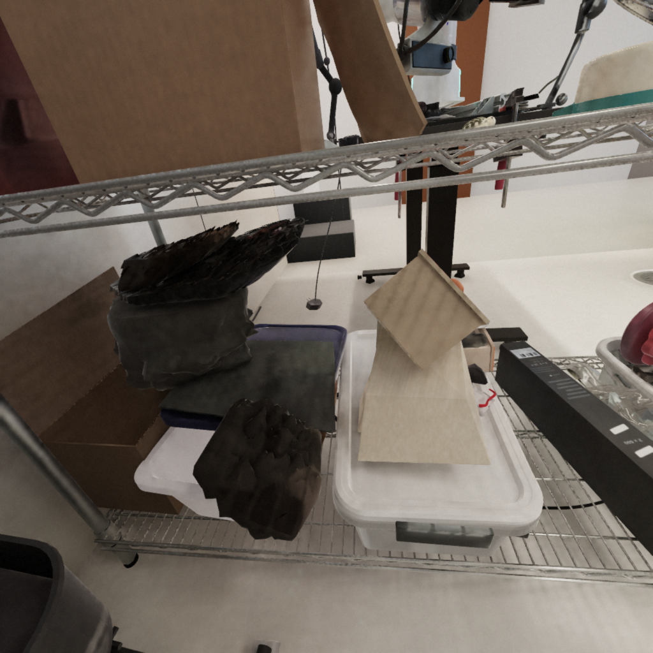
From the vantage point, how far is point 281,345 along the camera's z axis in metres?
0.692

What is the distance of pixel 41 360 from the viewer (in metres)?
0.570

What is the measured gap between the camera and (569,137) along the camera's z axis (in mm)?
617

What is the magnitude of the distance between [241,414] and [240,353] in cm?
21.3

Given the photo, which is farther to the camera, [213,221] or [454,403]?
[213,221]

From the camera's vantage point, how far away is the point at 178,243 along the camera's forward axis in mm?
571

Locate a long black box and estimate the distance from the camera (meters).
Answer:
[593,447], 0.535 meters

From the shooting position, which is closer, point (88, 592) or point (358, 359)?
point (88, 592)

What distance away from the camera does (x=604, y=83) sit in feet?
1.095

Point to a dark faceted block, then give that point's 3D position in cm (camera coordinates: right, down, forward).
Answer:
[246,464], at (-9.6, 16.6, 36.2)

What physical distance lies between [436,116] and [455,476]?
2.963 feet

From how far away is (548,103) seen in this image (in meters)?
0.832

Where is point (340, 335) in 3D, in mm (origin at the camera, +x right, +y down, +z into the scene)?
(34, 23, 746)

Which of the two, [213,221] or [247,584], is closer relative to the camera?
[247,584]

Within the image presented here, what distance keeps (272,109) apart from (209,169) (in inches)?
3.22

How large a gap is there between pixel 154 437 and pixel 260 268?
361 millimetres

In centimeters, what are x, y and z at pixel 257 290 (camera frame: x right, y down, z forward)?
(-40.4, -21.2, 177.3)

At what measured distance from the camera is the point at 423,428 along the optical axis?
0.409 m

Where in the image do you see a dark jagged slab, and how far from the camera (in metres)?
(199, 245), 0.558 metres

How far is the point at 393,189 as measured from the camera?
8.60 inches
